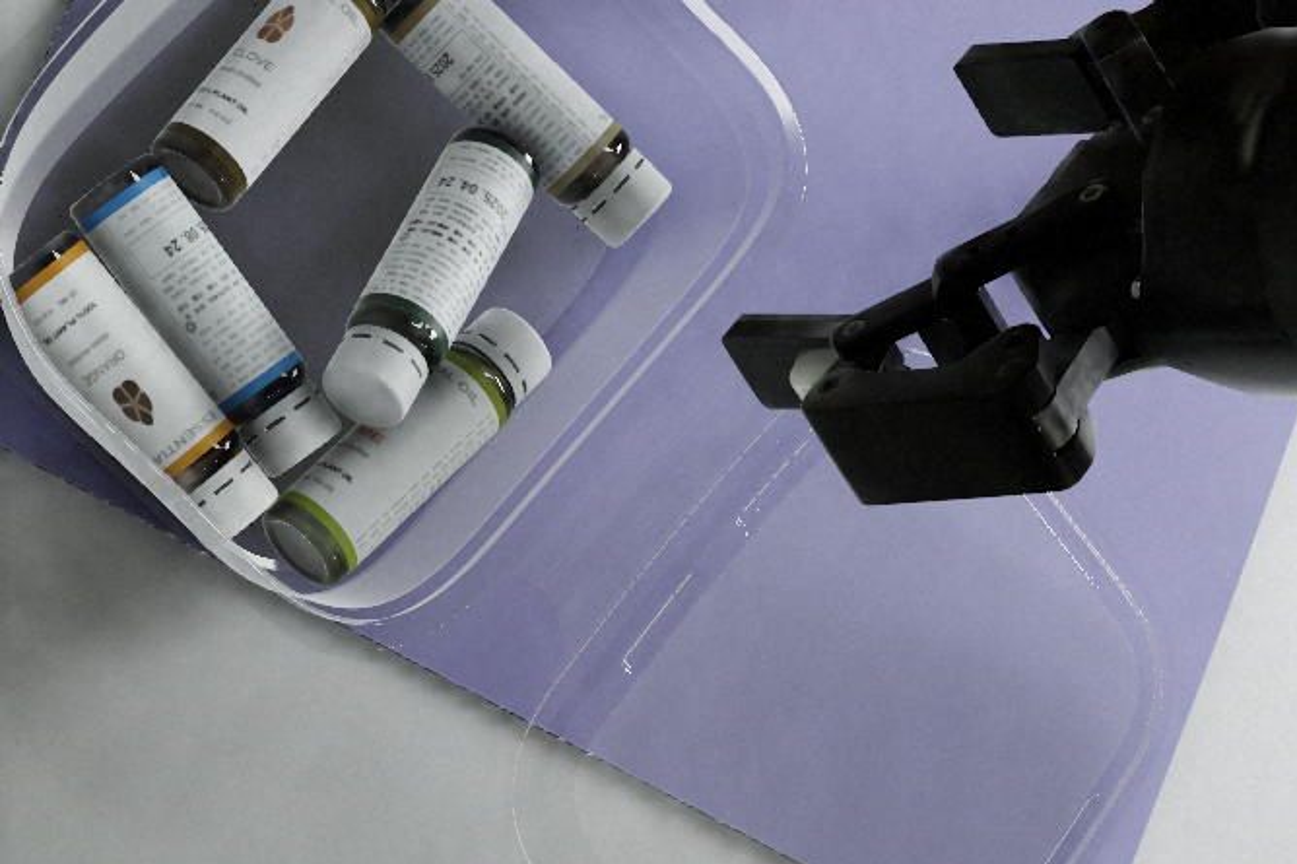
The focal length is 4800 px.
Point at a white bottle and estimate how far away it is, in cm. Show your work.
Position in the image: (243, 113)
Endpoints: (227, 52), (306, 118)
Span in the image = sqrt((306 - 227)**2 + (118 - 52)**2) = 103 px
True span ~ 2.4 cm
Depth = focal length * true span / span in the image = 4800 * 2.4 / 103 = 111.8 cm
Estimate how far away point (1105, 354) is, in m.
0.96
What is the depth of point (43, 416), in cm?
109.9
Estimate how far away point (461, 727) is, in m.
1.13
